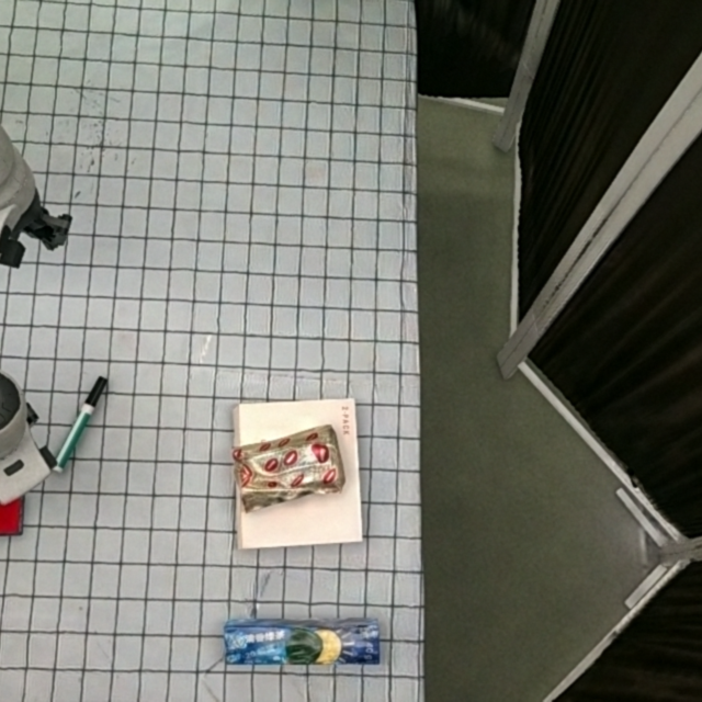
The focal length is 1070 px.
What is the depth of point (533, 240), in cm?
199.9
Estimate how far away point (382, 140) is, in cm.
167.8
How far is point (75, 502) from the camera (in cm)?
150.9
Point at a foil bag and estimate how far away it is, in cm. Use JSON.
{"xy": [319, 450], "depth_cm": 148.1}
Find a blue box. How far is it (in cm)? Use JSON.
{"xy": [333, 641], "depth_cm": 144.8}
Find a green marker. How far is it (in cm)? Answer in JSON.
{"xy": [69, 448], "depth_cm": 151.1}
